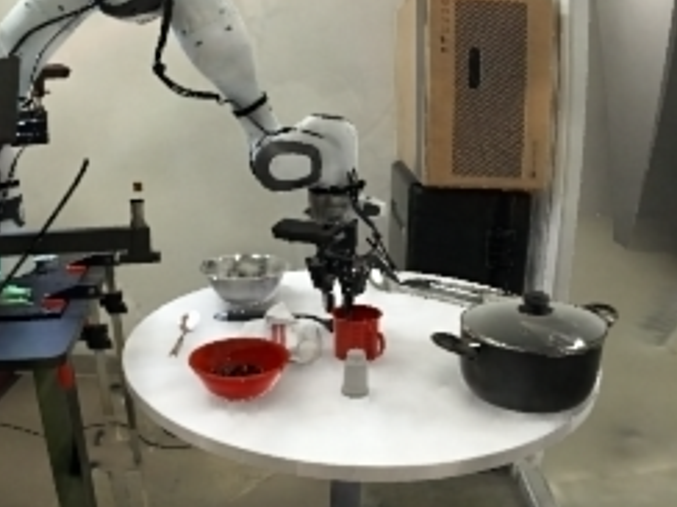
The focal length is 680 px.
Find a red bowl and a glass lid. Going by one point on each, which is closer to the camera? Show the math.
Red bowl: at (256, 347), depth: about 114.5 cm
Glass lid: at (559, 322), depth: about 98.3 cm
Compare the depths: 98.3 < 114.5
Closer to the camera: glass lid
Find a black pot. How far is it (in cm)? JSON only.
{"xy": [528, 394], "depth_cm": 96.0}
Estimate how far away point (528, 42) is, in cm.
158.1
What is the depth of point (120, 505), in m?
1.960
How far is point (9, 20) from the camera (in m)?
1.011
